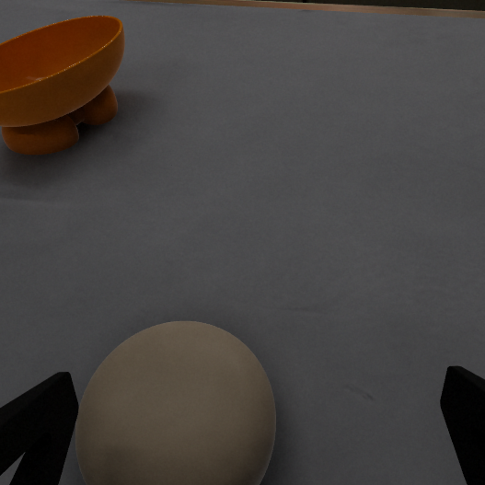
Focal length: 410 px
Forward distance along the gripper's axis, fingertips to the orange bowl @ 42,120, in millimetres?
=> 185 mm
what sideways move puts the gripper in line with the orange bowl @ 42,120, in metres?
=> left by 0.136 m
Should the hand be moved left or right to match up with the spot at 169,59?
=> left
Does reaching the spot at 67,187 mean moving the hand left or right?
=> left
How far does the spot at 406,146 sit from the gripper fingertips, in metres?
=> 0.221 m
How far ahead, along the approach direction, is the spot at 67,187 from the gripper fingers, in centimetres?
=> 16.6 cm
